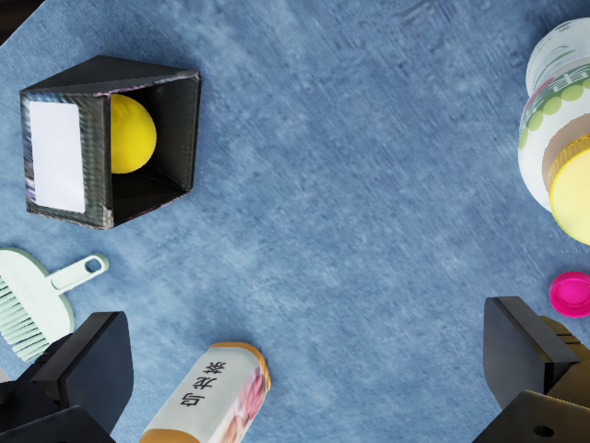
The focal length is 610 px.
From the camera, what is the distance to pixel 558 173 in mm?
211

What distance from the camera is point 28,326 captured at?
2.180ft

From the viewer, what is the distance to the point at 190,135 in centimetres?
49.9

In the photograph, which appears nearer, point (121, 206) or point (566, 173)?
point (566, 173)

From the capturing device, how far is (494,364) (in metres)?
0.138

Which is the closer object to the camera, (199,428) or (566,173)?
(566,173)

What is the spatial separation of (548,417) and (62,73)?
1.461 ft

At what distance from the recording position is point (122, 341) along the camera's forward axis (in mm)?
142

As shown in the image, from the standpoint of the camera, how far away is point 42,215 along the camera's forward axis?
454mm

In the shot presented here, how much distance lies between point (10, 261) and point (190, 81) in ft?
0.996

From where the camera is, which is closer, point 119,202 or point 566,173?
point 566,173

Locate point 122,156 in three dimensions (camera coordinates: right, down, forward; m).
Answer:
(-0.133, -0.050, 0.468)

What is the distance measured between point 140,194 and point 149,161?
0.110 feet

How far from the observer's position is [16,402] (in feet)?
0.328

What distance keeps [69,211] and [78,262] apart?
168mm

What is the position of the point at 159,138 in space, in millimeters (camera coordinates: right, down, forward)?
(-113, -69, 510)

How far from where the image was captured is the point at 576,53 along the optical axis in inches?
11.88
